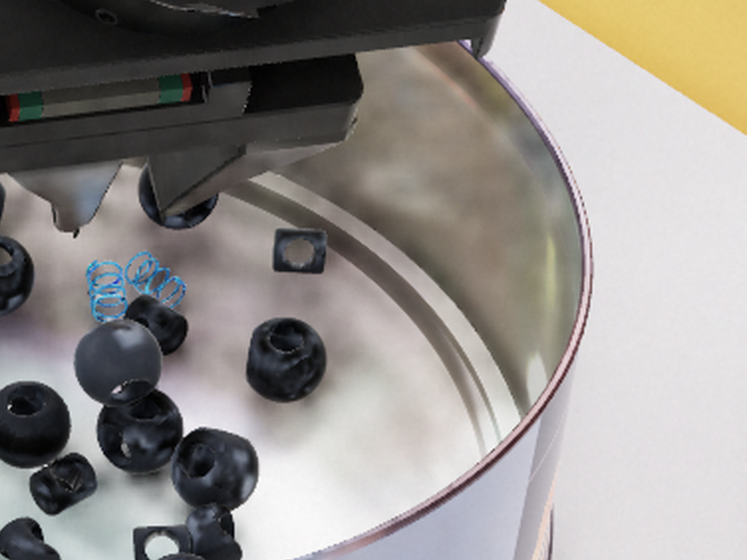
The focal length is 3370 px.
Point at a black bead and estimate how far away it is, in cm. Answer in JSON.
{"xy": [223, 467], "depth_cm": 57.7}
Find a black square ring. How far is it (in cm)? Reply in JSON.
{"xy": [281, 263], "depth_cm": 62.8}
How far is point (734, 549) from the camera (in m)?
0.591
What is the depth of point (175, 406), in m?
0.591
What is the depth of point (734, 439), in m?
0.611
